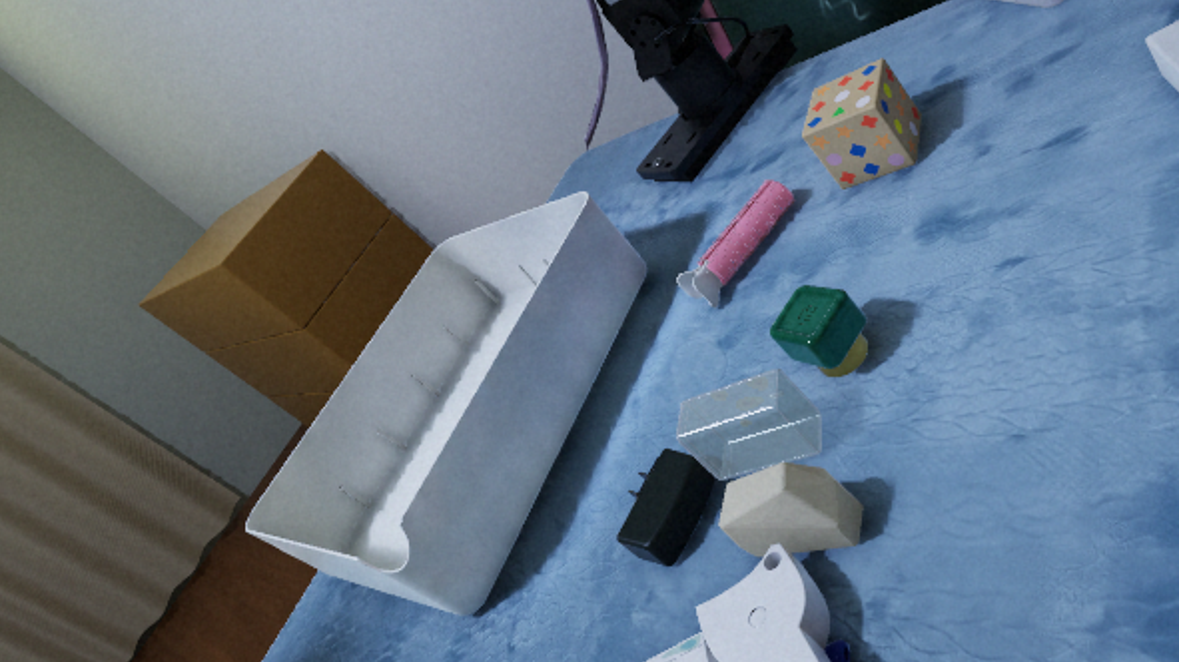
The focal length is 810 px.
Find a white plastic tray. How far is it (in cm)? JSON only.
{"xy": [360, 503], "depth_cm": 71.9}
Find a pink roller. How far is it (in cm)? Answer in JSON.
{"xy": [703, 284], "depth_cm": 57.5}
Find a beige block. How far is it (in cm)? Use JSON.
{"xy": [790, 521], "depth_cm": 37.6}
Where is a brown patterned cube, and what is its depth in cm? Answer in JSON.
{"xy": [870, 118], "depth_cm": 52.6}
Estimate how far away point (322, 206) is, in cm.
211.7
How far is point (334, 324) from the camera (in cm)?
208.3
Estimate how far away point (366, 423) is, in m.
0.738
